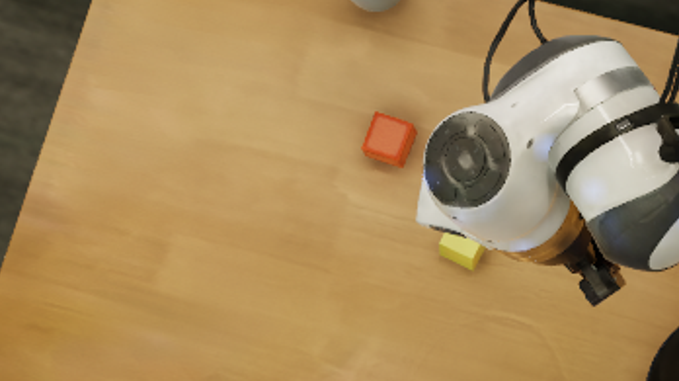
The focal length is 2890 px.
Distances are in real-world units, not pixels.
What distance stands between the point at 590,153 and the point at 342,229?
0.575 m

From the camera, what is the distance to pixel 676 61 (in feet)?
6.968

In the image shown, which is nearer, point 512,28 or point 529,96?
point 529,96

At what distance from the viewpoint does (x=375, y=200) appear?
103.07 inches

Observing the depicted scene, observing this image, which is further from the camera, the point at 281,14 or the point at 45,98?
the point at 45,98

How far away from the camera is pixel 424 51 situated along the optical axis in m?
2.644

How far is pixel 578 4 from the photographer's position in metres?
3.411

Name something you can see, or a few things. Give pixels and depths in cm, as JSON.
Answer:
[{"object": "red cube block", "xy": [381, 145], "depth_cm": 259.9}]

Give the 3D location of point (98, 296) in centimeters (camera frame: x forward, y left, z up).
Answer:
(263.5, 22.0, -9.6)

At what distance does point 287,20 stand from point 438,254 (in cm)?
26.4

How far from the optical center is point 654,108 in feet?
6.812

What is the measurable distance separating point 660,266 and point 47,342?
0.743 m

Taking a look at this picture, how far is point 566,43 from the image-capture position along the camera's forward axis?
210.8 centimetres

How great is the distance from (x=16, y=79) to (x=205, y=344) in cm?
96.0

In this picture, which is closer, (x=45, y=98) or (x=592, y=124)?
(x=592, y=124)

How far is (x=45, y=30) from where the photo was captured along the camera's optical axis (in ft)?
11.479

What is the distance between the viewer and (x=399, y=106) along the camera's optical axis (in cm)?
263.5

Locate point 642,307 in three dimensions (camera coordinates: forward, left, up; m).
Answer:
(2.559, -0.269, -0.104)
